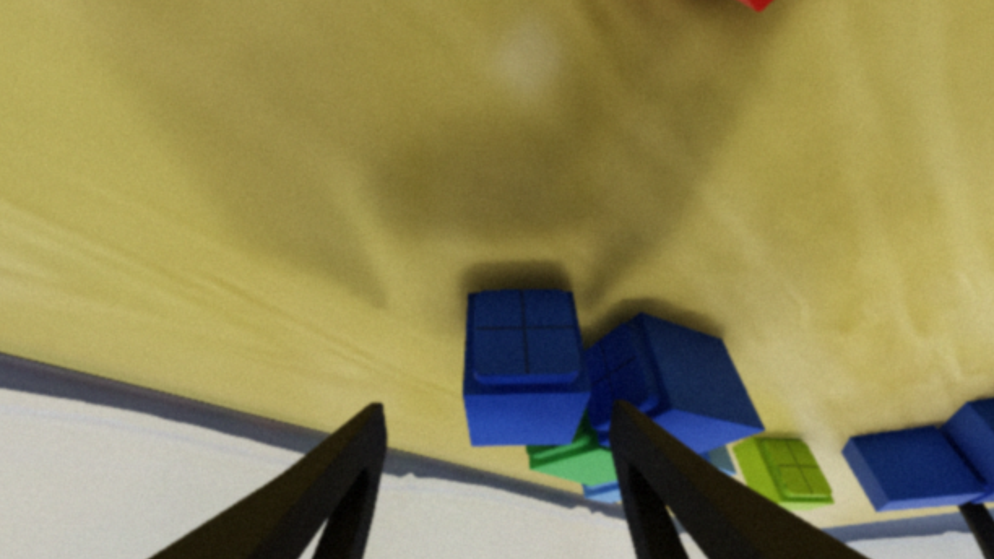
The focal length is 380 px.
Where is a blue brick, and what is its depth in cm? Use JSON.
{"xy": [510, 403], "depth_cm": 9.6}
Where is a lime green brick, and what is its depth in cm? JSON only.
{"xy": [777, 462], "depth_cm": 20.1}
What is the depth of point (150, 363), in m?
0.141
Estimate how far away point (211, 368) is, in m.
0.145
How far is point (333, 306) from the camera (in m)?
0.118
